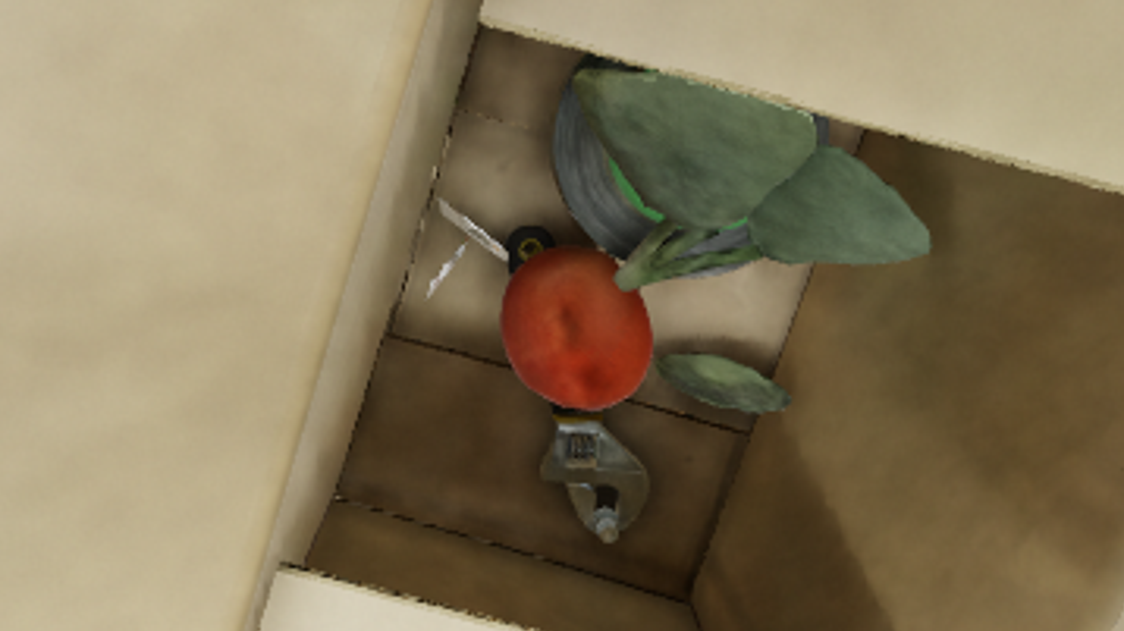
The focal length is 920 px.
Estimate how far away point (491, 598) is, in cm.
44.0
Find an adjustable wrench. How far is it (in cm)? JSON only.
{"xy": [594, 469], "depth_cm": 47.8}
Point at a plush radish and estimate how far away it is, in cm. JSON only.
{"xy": [560, 315], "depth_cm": 39.3}
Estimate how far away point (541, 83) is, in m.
0.464
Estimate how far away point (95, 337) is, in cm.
18.5
